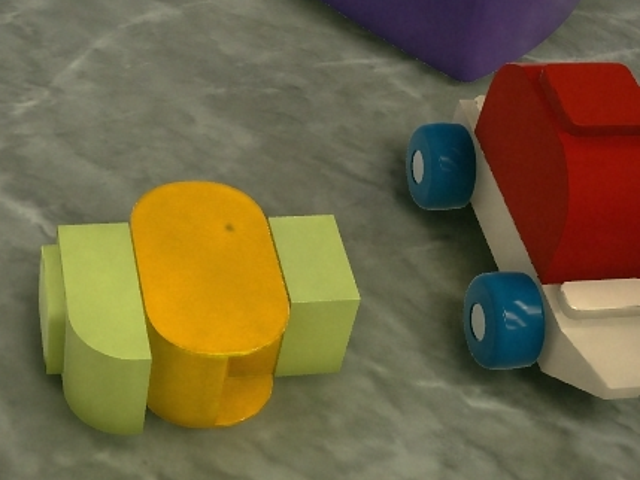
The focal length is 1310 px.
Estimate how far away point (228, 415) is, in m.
0.352
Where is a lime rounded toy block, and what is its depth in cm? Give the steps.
Position in the image: (120, 358)
Endpoints: (84, 225), (105, 432)
Span in the image = √((105 − 84)² + (432 − 225)²) = 208 px
Actual span ≈ 5.5 cm
Distance = focal length × actual span ÷ span in the image = 1310 × 5.5 ÷ 208 = 34.6 cm
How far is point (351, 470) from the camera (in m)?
0.348
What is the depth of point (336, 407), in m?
0.362
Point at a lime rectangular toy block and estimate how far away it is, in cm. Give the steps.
Position in the image: (325, 312)
Endpoints: (312, 216), (318, 373)
Span in the image = √((318 − 312)² + (373 − 216)²) = 157 px
Actual span ≈ 4.4 cm
Distance = focal length × actual span ÷ span in the image = 1310 × 4.4 ÷ 157 = 36.7 cm
